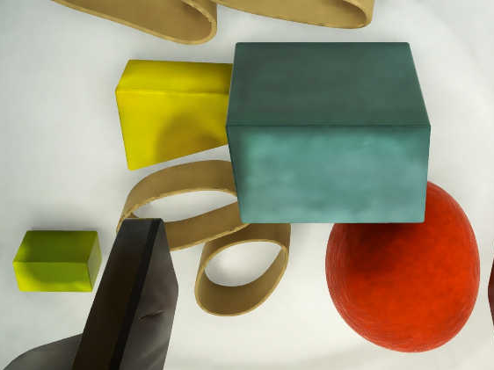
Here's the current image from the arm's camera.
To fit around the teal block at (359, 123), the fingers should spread 1.6 inches.
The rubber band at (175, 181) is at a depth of 7.1 inches.
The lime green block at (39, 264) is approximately 1.0 inches in width.
